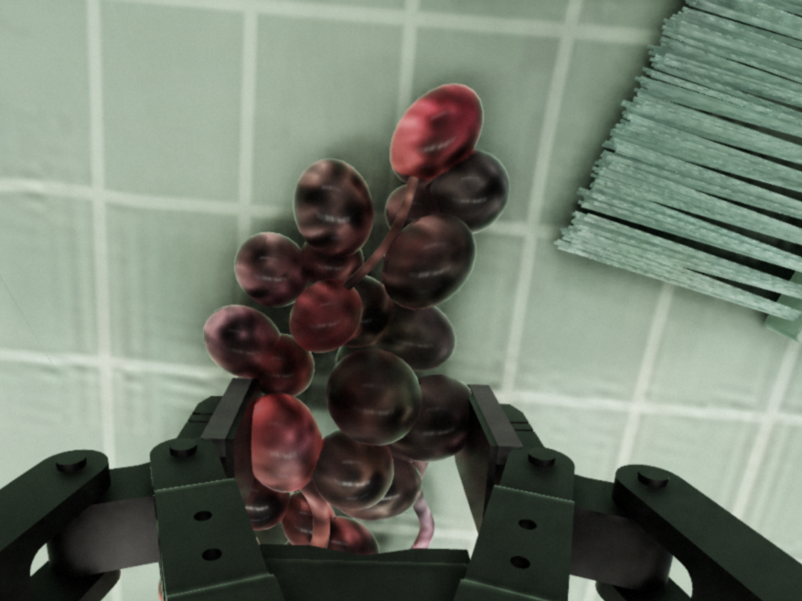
Is the gripper pointing at the green hand brush at pixel (648, 127) tightly enough, meaning within 4 centimetres? Answer in JSON.
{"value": false}
